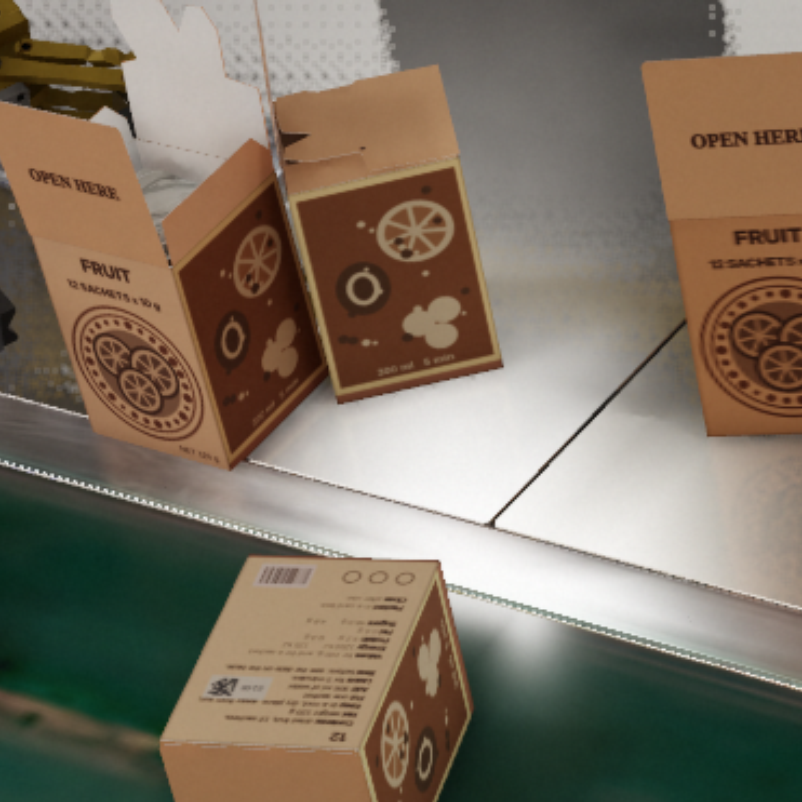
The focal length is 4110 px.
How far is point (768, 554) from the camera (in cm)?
153.5
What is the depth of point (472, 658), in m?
1.523
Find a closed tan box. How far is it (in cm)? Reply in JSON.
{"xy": [288, 779], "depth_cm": 139.9}
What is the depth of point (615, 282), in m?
1.701
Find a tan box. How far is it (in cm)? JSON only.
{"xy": [204, 249], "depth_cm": 160.1}
